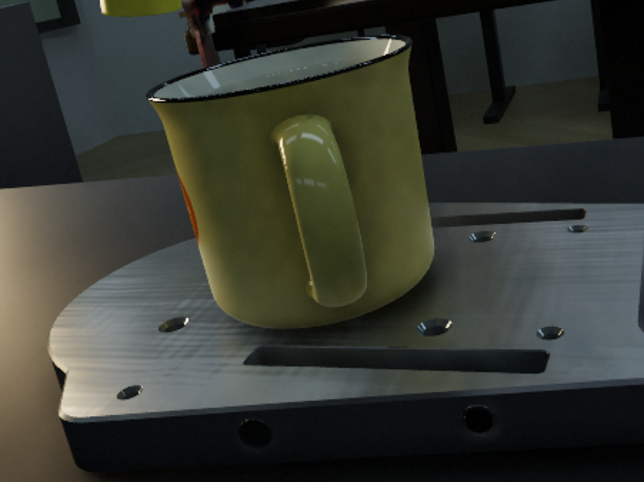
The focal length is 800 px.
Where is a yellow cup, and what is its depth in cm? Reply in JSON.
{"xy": [351, 238], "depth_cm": 22.3}
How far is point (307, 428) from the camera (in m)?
0.232
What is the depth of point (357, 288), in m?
0.235
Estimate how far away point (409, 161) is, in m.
0.275
